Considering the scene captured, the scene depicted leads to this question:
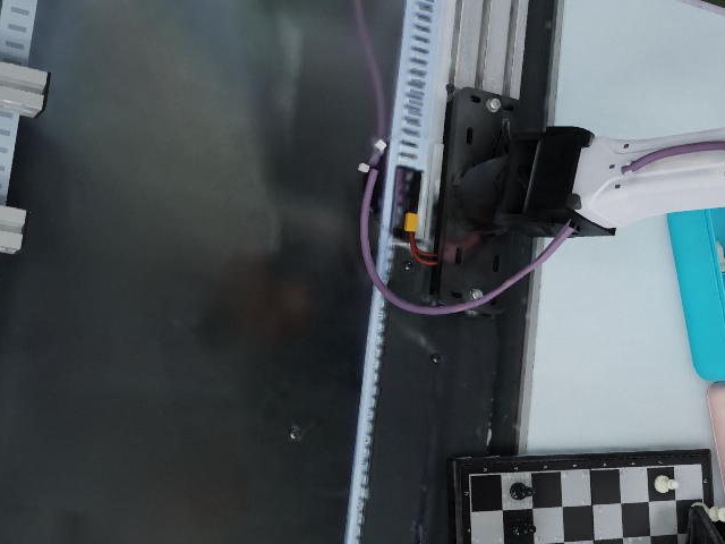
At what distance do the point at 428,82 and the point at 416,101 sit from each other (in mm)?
22

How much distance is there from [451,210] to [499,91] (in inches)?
5.66

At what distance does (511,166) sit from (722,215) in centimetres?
32.5

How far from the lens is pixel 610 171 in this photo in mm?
1066

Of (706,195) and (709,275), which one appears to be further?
(709,275)

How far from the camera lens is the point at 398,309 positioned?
1206mm

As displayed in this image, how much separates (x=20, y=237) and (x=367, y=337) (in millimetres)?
325

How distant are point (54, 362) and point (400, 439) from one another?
308 millimetres

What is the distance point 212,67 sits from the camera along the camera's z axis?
116.1 cm

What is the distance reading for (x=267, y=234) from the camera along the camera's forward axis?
116.4 centimetres

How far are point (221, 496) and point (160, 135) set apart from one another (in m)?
0.30

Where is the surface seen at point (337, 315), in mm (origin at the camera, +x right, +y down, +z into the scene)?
(-22, 38, 1183)

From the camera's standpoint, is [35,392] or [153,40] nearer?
[35,392]

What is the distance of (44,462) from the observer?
1063mm

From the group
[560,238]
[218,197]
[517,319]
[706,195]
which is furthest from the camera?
[517,319]

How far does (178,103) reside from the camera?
1144mm

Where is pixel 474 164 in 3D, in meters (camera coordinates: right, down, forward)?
(0.100, -0.095, 1.215)

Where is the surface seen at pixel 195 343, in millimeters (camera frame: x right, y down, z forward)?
(-138, 59, 1126)

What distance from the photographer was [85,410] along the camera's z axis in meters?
1.08

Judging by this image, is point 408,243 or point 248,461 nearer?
point 248,461

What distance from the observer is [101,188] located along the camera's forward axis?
110.7 cm

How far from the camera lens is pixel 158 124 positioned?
113.4cm

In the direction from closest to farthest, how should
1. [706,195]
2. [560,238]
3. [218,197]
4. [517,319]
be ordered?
[706,195]
[560,238]
[218,197]
[517,319]
